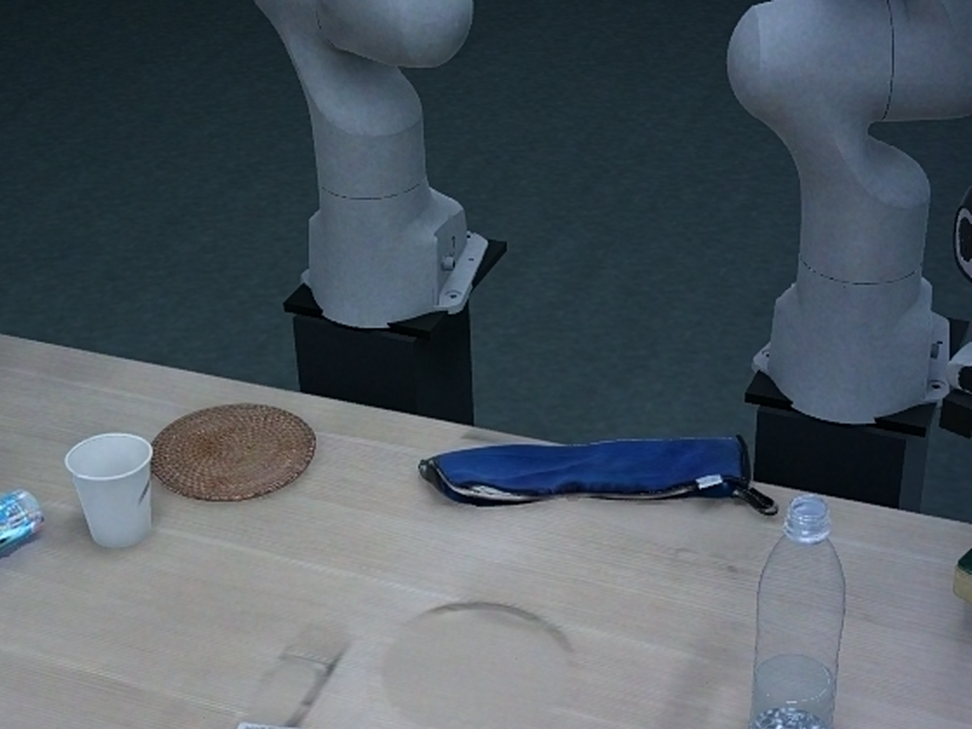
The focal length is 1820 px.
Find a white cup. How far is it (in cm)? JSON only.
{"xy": [106, 464], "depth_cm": 161.0}
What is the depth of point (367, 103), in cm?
177.5
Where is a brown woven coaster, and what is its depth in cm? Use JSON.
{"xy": [186, 457], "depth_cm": 169.4}
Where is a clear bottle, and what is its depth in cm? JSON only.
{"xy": [801, 566], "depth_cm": 122.8}
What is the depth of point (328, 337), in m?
1.903
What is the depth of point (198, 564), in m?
1.565
